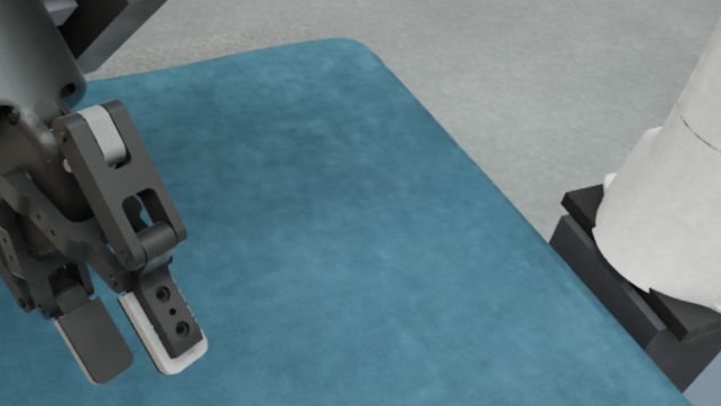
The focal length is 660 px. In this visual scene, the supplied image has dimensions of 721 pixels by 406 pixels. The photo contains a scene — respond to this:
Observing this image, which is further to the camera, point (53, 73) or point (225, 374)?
point (225, 374)

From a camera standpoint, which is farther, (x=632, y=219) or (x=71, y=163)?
(x=632, y=219)

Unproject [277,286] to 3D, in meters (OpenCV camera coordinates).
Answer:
(-0.067, 0.068, 0.538)

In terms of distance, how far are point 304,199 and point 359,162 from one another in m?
0.08

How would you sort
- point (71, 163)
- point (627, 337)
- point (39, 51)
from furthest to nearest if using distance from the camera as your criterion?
point (627, 337), point (39, 51), point (71, 163)

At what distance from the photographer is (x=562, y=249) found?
2.142 feet

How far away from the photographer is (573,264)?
2.104ft

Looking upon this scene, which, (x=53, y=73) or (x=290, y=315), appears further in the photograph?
(x=290, y=315)

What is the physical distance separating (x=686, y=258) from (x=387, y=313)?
0.817ft

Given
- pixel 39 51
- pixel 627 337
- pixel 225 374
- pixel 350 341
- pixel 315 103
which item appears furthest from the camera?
pixel 315 103

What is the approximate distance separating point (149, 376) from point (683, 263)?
42.9 centimetres

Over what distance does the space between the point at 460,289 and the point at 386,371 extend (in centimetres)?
10.6

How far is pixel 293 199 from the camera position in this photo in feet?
2.01

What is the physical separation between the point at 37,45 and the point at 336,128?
1.473ft

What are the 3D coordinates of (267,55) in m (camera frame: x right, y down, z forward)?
(-0.109, -0.172, 0.780)

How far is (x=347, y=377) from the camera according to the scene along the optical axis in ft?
1.59

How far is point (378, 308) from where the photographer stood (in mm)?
534

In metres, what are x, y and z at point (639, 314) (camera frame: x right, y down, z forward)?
(0.240, 0.096, 0.573)

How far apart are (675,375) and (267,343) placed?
1.408 feet

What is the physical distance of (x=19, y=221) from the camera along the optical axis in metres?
0.28

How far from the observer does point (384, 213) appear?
0.61 m

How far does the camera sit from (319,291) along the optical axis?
1.771 feet

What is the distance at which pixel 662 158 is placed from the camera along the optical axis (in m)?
0.54
